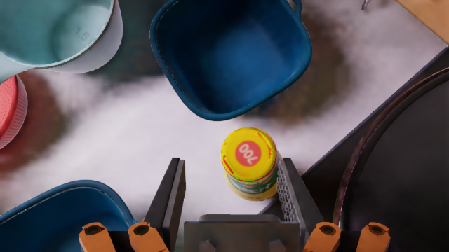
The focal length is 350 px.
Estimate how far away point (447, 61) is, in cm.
46.6
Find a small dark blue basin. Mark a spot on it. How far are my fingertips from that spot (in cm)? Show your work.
Where the fingertips would meet: at (231, 170), depth ≈ 21.4 cm
Small dark blue basin: at (259, 39), depth ≈ 50.7 cm
Forward = object depth − fingertip depth = 50.7 − 21.4 = 29.3 cm
Right of the fingertips ≈ 4.7 cm
Down from the fingertips ≈ -15.2 cm
Total distance = √(forward² + right² + down²) = √(29.3² + 4.7² + (-15.2)²) = 33.3 cm
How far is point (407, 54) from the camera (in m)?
0.482
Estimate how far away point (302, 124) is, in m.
0.478
